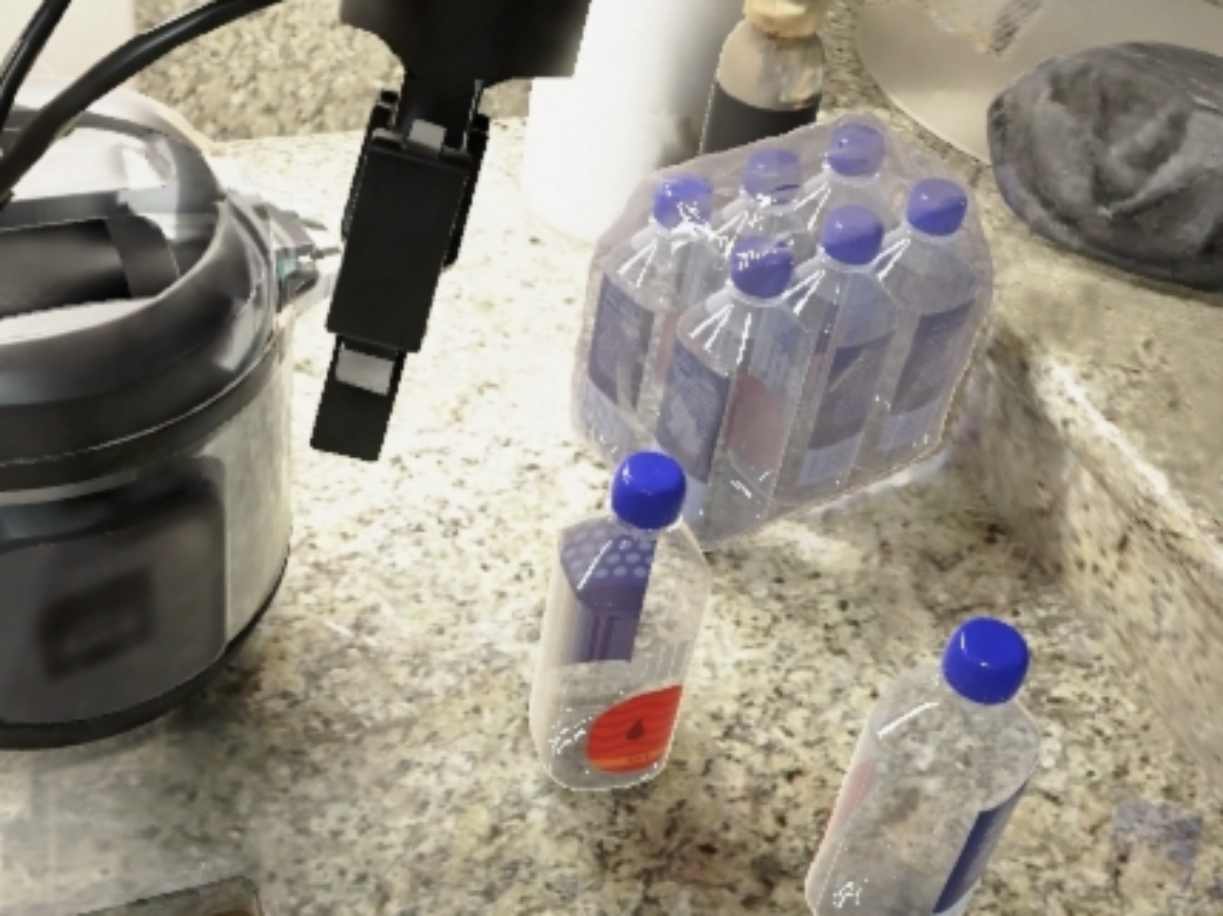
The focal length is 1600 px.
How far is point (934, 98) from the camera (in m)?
1.087
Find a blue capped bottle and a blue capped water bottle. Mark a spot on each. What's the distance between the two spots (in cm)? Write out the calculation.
Blue capped bottle: at (587, 672), depth ≈ 70.4 cm
Blue capped water bottle: at (900, 857), depth ≈ 66.1 cm
Difference in the image plane ≈ 14.7 cm
Depth difference = 70.4 − 66.1 = 4.3 cm
Distance = √(difference in the image plane² + depth difference²) = √(14.7² + 4.3²) = 15.3 cm
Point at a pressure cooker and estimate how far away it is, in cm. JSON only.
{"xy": [52, 638], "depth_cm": 65.8}
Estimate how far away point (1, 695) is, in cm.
67.4
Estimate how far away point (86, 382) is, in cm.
60.7
